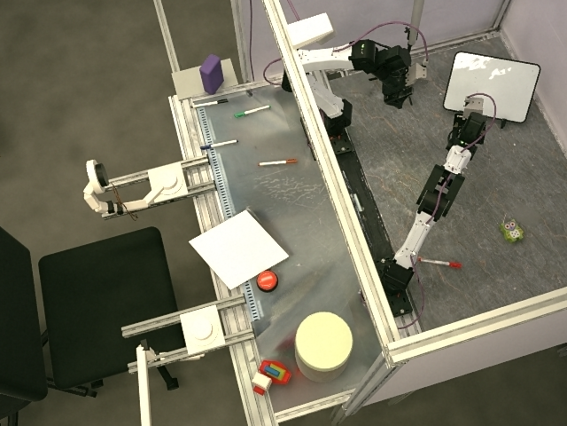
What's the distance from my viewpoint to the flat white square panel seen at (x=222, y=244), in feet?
about 6.6 ft
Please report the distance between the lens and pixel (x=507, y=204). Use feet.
about 6.8 ft
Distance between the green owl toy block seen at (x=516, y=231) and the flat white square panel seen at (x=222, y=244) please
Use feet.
about 3.2 ft
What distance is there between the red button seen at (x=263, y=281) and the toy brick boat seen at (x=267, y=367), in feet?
about 0.9 ft
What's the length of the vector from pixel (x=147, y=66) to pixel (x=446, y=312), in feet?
about 7.1 ft
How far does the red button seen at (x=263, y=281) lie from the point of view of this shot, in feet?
about 6.4 ft
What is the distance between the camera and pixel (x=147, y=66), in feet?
about 10.7 ft
